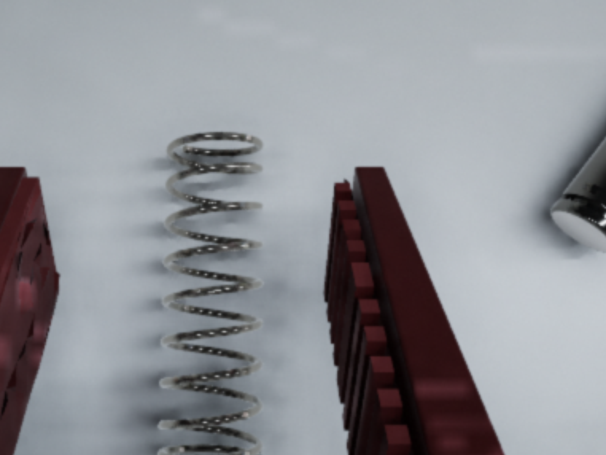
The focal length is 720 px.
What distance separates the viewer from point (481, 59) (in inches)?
5.24

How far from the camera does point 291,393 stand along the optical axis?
0.401 feet

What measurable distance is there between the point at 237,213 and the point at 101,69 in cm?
3.6

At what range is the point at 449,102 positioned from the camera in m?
0.132

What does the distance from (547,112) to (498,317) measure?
0.124 feet

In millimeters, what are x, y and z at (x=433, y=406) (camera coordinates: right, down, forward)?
(12, 16, 68)

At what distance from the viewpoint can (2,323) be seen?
0.079m

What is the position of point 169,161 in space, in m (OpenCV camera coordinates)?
(-0.024, -0.012, 0.125)

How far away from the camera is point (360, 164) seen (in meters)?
0.128

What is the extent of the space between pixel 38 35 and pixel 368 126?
0.203 ft

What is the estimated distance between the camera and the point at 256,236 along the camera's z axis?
4.92 inches

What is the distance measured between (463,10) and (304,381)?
0.073 metres

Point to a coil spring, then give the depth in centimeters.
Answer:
(194,379), 10.6 centimeters

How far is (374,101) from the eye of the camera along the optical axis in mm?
130

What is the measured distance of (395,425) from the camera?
6.7cm
